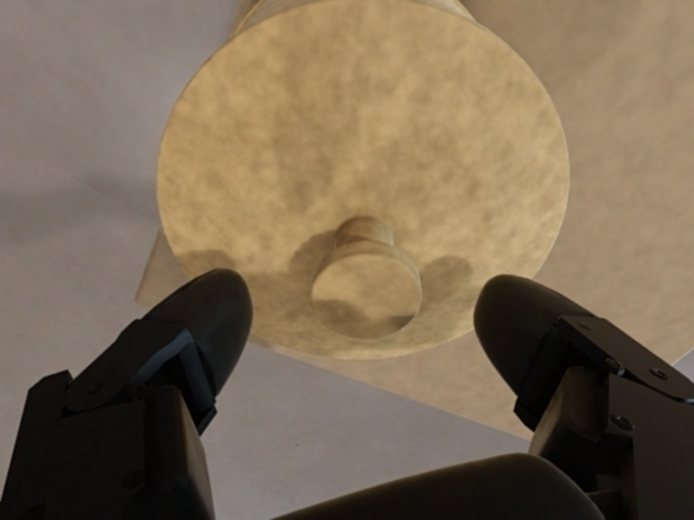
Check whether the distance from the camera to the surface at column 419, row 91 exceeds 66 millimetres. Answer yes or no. Yes.
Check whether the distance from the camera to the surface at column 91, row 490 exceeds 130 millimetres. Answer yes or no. No.
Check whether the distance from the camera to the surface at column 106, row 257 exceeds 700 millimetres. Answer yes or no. Yes.
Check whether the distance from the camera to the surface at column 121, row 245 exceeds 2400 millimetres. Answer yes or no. No.
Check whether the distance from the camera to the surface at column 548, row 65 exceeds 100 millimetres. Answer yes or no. Yes.
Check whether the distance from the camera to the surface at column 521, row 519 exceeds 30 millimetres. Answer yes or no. Yes.
